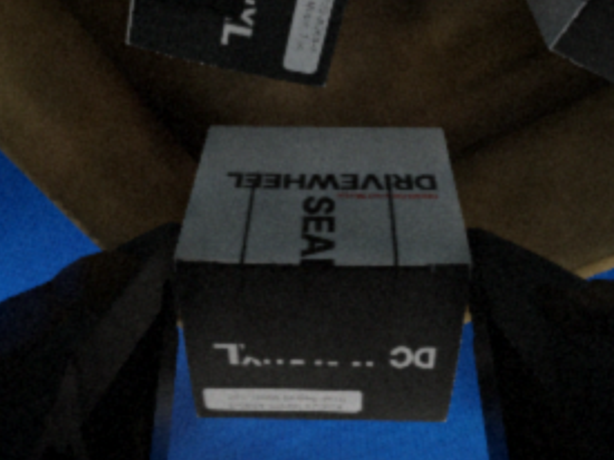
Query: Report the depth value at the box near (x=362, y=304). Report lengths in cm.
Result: 15.2 centimeters
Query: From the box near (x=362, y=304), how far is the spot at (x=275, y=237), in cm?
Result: 2.2 centimeters
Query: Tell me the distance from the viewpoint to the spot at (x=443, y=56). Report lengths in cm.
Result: 23.6 centimeters
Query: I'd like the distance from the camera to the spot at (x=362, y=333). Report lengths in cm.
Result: 15.6 centimeters
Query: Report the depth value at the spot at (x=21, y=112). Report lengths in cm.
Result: 19.1 centimeters
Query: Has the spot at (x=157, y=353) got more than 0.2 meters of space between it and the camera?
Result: no
